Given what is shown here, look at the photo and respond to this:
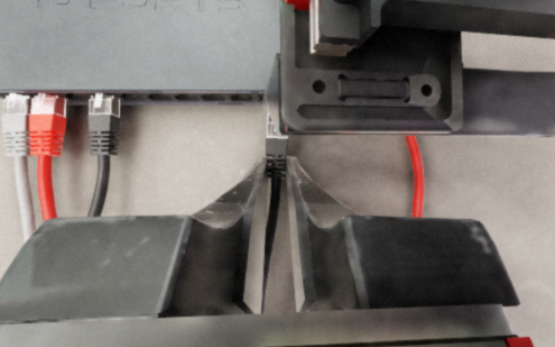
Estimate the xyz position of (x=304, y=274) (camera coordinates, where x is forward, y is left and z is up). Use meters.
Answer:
(0.075, -0.008, -0.027)

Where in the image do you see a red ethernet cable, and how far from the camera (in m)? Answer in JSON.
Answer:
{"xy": [51, 208], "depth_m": 0.150}

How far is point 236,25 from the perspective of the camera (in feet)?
0.468

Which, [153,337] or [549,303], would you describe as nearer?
[153,337]

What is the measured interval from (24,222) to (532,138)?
304 millimetres

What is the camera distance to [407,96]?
0.067m

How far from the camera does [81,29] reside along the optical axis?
0.144m

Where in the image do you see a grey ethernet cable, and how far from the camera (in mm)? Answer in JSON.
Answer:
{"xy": [19, 165], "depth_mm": 152}

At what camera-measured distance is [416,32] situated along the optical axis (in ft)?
0.225

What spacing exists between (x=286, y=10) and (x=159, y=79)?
0.334 feet

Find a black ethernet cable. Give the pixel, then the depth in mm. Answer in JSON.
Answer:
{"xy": [103, 165], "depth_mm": 152}

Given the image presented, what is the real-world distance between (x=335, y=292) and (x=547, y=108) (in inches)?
3.71

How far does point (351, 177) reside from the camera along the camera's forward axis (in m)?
0.165

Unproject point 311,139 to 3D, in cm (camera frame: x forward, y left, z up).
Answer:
(16.6, -2.2, 2.2)

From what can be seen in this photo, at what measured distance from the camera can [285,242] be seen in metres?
0.164

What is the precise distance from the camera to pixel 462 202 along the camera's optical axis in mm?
163

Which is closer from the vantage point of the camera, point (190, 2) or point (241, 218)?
point (241, 218)

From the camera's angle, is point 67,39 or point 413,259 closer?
point 413,259

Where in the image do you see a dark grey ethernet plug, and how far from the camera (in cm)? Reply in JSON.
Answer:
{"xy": [100, 107], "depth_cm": 14.8}

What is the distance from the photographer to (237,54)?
0.466ft

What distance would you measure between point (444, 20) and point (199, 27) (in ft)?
0.414

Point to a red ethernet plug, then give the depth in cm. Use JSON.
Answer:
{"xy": [48, 127], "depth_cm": 14.9}
